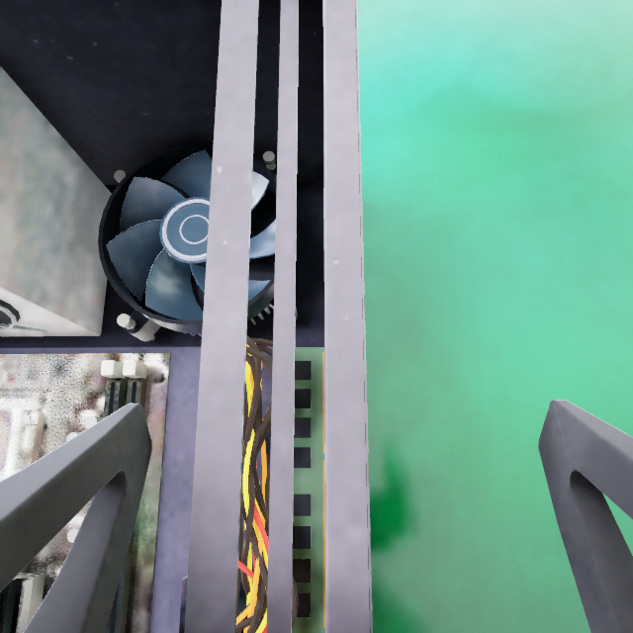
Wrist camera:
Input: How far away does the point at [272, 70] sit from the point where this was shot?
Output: 20.5 cm.
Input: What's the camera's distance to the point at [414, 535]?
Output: 26.3 cm.
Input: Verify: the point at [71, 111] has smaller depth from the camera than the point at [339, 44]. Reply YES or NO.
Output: NO.
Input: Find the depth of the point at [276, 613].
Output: 10.2 cm.
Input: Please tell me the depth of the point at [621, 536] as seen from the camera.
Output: 9.3 cm.
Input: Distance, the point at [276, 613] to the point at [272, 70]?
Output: 19.1 cm.
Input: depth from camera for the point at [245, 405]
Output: 21.6 cm.
